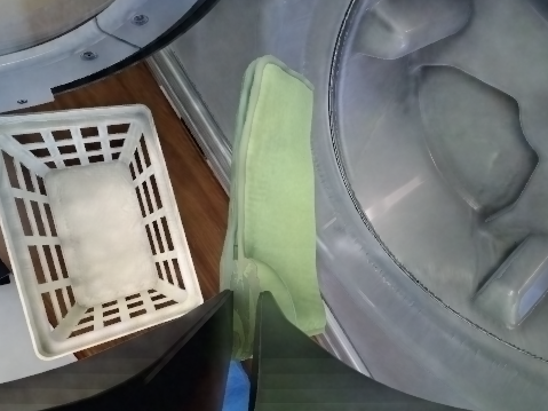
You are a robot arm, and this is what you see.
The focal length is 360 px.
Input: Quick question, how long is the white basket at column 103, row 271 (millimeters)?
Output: About 151 millimeters.
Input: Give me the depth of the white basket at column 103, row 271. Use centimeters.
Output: About 28.0 centimeters.
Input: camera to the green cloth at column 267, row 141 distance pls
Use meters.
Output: About 0.126 meters.
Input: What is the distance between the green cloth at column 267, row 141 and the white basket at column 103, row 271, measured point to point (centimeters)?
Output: About 21.4 centimeters.
